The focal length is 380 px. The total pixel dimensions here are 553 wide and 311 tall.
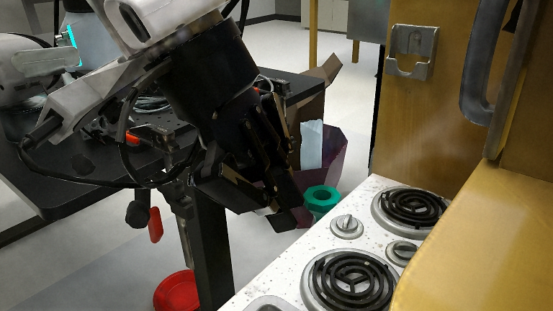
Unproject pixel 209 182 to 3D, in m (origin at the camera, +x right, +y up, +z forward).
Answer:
(-0.046, -0.018, 0.254)

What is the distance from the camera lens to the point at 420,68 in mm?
572

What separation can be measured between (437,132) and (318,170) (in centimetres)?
74.3

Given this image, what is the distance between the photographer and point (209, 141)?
272 mm

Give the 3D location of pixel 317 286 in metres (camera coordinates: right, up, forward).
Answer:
(0.051, -0.165, 0.472)

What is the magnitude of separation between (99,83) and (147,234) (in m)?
1.309

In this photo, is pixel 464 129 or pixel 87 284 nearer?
pixel 464 129

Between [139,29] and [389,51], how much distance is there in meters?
0.479

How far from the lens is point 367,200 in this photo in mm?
664

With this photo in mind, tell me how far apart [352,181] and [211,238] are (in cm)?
109.0

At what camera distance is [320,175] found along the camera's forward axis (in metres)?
1.367

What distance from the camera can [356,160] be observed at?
6.352 ft

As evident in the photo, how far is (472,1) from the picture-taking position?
52.2 cm

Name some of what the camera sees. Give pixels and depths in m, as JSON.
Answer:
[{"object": "hob knob", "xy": [406, 255], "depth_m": 0.527}]

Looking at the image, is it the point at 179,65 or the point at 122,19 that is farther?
the point at 179,65

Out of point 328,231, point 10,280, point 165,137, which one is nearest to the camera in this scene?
point 165,137

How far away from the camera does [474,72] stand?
28.7 cm

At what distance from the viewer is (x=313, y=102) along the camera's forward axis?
1.301 metres
